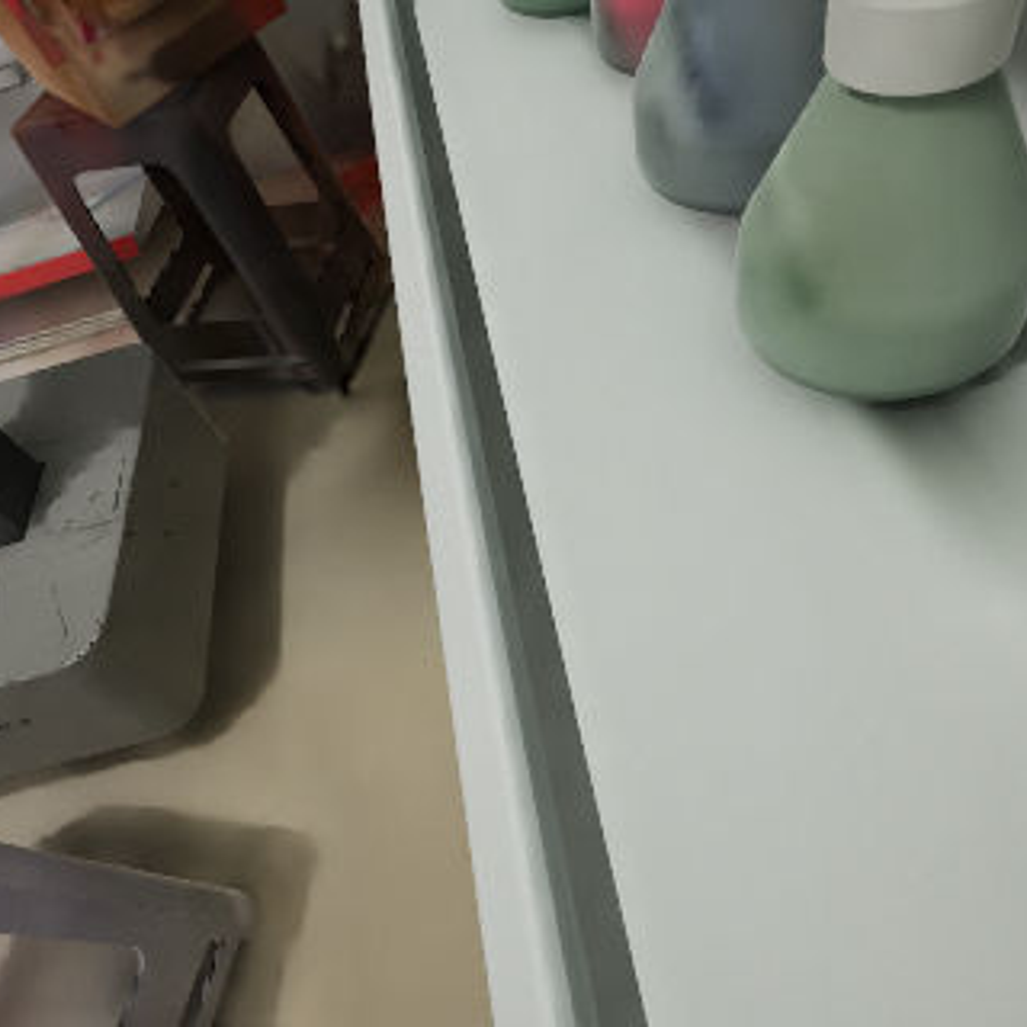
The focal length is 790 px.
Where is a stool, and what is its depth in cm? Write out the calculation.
Pixel: (293, 322)
Opposite edges: (106, 283), (326, 155)
Apparent size = sqrt((326 - 106)^2 + (283 - 155)^2) = 255 px
Actual size ≈ 40.6 cm
Distance from the camera = focal length * actual size / apparent size = 790 * 40.6 / 255 = 125.8 cm
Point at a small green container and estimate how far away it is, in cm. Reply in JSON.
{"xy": [938, 271], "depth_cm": 12.3}
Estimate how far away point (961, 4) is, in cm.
10.1
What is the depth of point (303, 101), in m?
1.692
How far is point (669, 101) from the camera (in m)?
0.171
